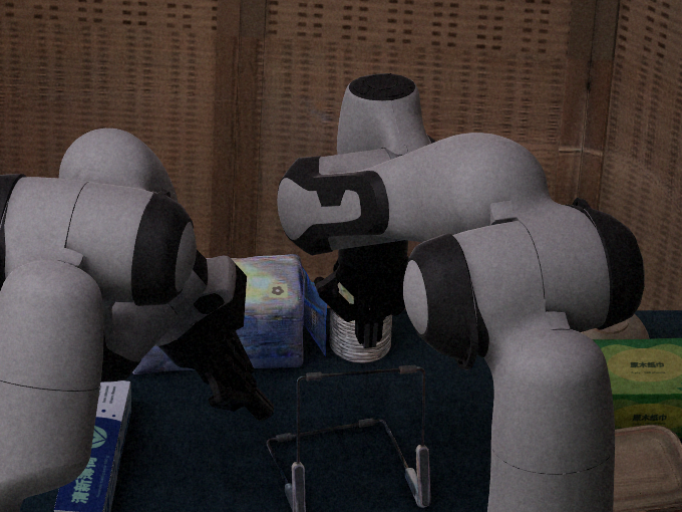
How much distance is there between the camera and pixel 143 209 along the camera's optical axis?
2653 mm

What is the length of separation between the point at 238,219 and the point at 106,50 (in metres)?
0.342

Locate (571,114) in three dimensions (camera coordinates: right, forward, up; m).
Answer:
(0.326, 4.035, 0.200)

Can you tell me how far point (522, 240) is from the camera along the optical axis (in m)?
2.521

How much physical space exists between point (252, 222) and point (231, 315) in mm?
1063

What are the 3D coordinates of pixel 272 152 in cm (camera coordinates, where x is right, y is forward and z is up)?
(-9.9, 412.5, 15.0)

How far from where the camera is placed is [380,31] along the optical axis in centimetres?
397.7

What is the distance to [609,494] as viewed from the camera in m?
2.537

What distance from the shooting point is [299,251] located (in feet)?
13.906

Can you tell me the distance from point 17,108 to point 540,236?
5.634 ft

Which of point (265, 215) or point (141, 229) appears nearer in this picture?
point (141, 229)

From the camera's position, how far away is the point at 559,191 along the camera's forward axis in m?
4.123

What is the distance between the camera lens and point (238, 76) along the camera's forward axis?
4.040 m

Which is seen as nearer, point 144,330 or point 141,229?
point 141,229

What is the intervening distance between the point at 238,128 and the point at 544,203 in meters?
1.555

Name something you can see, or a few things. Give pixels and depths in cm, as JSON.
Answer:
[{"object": "wire stand", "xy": [421, 496], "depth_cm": 323.7}]

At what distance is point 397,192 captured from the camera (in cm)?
270.0

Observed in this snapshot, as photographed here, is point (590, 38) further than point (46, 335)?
Yes
